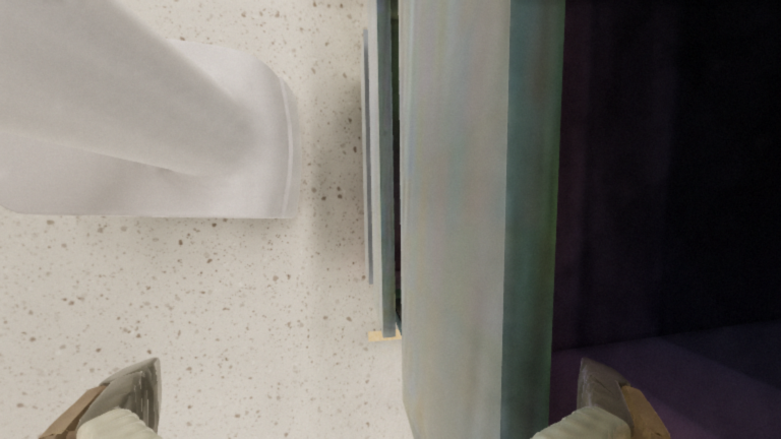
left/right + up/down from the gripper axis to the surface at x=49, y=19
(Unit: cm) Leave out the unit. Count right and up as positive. -22.2, 20.0
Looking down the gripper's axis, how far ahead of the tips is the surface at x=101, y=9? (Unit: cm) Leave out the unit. 8.4
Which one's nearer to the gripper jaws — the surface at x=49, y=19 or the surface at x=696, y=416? surface at x=696, y=416
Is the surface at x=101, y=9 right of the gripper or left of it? left
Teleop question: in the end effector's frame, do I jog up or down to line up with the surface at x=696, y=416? down
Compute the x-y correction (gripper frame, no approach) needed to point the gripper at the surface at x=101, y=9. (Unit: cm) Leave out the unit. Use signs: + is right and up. -22.9, 23.5
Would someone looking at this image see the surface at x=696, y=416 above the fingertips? no
